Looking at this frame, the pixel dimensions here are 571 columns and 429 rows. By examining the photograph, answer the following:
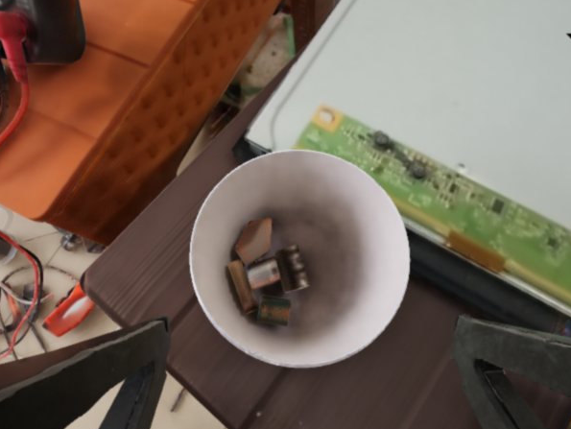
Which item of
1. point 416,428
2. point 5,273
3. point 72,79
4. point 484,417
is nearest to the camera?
point 484,417

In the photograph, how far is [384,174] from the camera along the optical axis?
16.2 centimetres

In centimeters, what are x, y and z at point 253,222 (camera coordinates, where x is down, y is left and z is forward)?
(0.4, 1.7, 15.2)

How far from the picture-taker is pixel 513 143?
17.2 centimetres

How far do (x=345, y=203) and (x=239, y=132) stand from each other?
8.6cm

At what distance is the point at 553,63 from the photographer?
19.1cm

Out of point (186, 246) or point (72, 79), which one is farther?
point (72, 79)

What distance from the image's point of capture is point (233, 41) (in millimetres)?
276

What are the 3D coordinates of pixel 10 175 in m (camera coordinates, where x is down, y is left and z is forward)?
(-0.023, 0.162, 0.169)

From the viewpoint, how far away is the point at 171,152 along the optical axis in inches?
9.92

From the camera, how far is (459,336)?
90 mm

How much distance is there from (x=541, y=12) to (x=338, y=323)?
0.236m

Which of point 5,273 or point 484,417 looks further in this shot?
point 5,273

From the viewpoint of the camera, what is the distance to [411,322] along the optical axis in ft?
0.509

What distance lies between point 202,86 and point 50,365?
253 millimetres

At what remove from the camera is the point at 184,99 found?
24.2 centimetres

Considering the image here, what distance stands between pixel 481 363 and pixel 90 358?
0.318 feet
